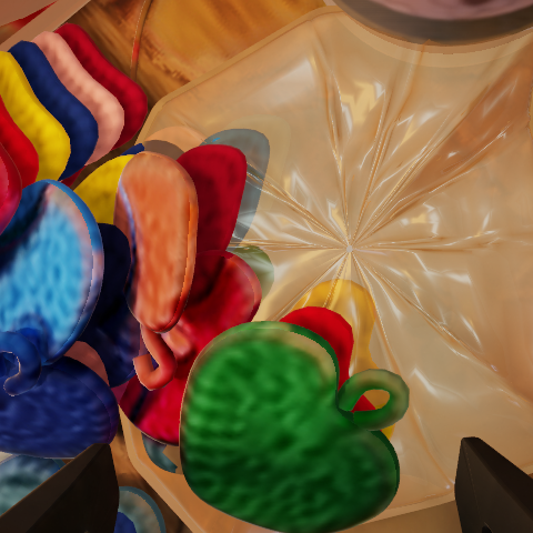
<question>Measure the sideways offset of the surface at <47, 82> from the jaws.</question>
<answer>Something like 0.054 metres left.</answer>
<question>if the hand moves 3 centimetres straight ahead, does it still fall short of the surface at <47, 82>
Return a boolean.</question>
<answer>true</answer>
